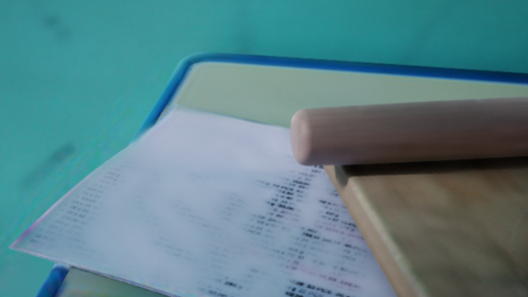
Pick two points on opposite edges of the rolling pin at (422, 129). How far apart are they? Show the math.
Actual size ≈ 2.6 cm
Edges: (421, 101), (424, 160)
Size in pixels = √((424 − 421)² + (160 − 101)²) = 59 px
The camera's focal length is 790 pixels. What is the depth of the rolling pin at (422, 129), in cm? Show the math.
Distance = focal length × actual size / size in pixels = 790 × 2.6 / 59 = 34.8 cm
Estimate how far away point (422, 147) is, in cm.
33.5
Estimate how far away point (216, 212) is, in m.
0.338
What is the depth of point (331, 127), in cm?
32.7
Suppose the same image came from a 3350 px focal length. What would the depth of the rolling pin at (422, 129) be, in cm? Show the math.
Distance = focal length × actual size / size in pixels = 3350 × 2.6 / 59 = 147.6 cm
